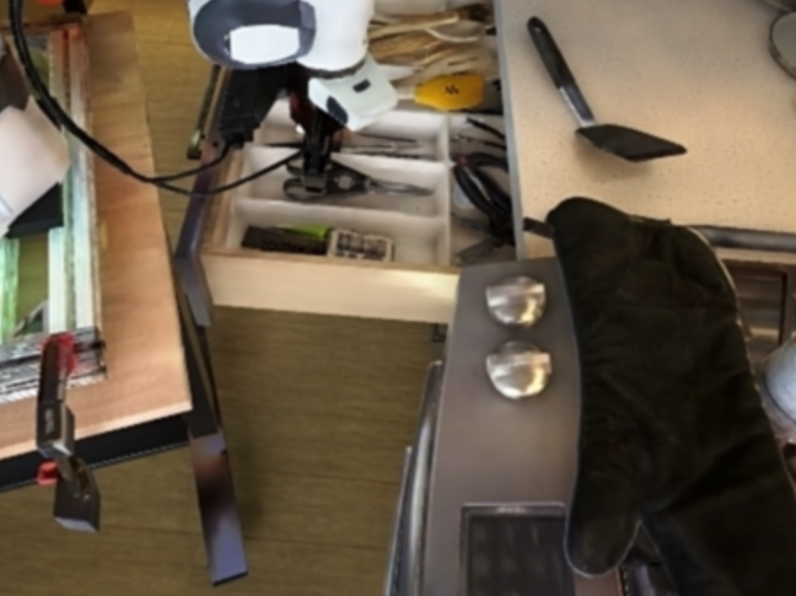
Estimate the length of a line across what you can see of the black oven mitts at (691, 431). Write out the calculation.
True size ~ 15.8 cm
Opposite edges: (574, 472), (764, 406)
Size in pixels = sqrt((764 - 574)**2 + (472 - 406)**2) = 201 px
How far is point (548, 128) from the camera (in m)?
0.775
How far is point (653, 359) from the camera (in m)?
0.511
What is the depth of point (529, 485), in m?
0.522
